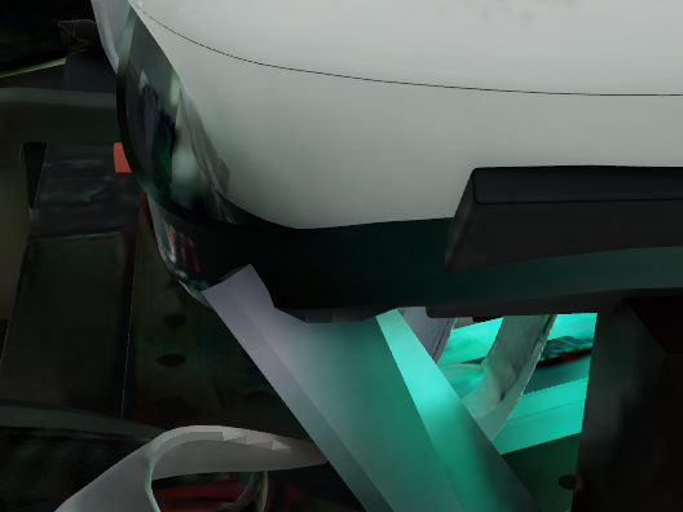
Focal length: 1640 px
Checking: how far is point (599, 405) from my camera right now, in mm?

around 301mm

If I'm looking through this camera, how far away is point (278, 270), in mm?

around 276mm

What depth does the camera see point (582, 12) at, in mm?

around 206mm

Point (278, 270) and point (175, 1): distance, in mm?

around 70mm

Report the depth value at point (43, 303). Measure in mm.

around 543mm

Work out how far point (175, 1) is from the camera's viewpoint. Measure in mm.

around 217mm

